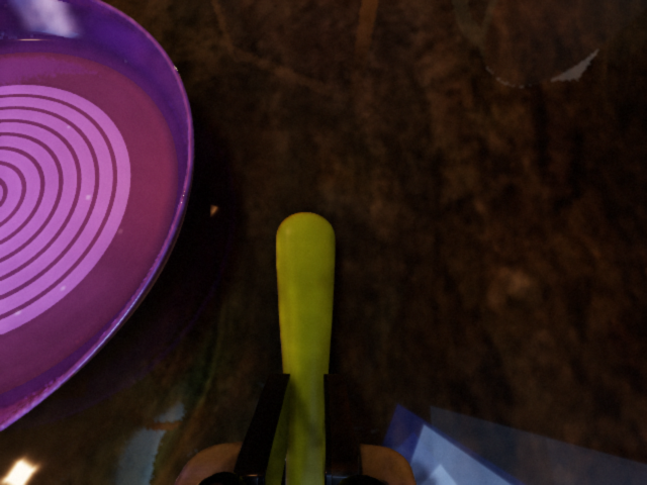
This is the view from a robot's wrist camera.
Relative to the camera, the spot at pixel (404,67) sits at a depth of 14.1 cm.
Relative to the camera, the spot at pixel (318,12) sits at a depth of 15.1 cm.
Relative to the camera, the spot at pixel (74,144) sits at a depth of 11.7 cm.
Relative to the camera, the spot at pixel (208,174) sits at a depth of 12.1 cm.
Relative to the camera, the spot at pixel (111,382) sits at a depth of 9.7 cm.
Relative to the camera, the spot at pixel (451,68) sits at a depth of 14.1 cm.
